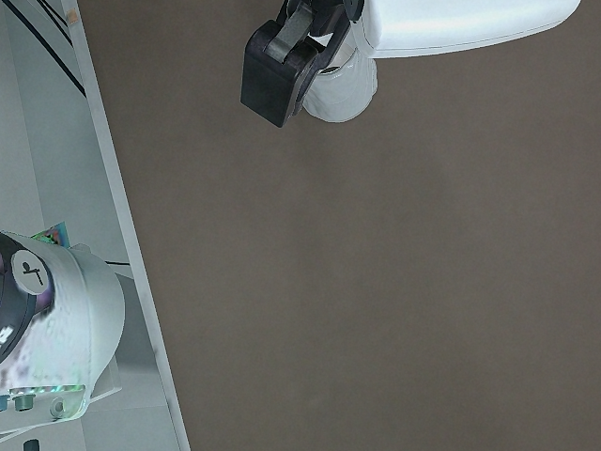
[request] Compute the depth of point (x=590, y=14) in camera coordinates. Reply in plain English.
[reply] Roughly 36.0 cm from the viewpoint.
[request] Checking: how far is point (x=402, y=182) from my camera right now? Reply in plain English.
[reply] Point (x=402, y=182) sits about 35.6 cm away.
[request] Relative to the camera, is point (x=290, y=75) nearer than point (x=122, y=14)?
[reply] yes
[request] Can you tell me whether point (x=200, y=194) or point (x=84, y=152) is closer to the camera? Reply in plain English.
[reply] Looks like point (x=200, y=194).
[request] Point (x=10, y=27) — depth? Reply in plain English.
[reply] It's 159.5 cm away.
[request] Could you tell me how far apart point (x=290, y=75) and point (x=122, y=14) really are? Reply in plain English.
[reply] They're about 32.2 cm apart.
